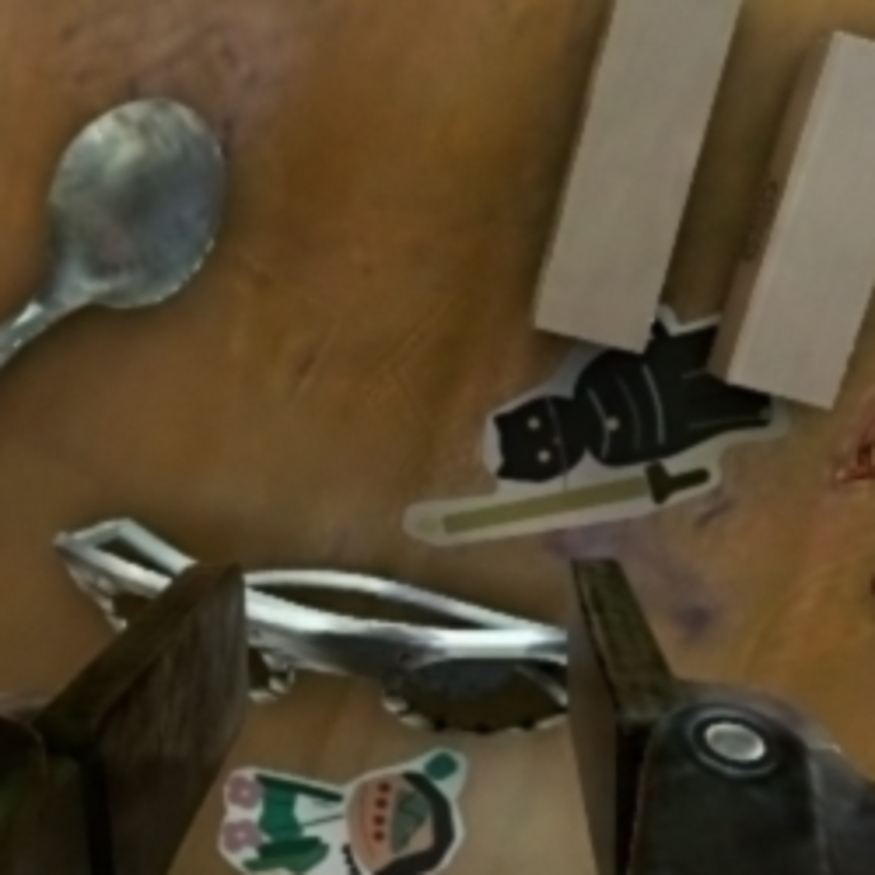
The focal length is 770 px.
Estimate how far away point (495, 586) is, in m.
0.188
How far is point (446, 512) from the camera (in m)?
0.185
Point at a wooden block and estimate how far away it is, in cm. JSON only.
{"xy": [582, 292], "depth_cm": 16.3}
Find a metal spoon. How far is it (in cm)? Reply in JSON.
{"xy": [131, 239], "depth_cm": 17.4}
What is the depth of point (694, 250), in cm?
17.7
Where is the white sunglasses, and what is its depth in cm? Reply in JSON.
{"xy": [435, 691], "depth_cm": 16.8}
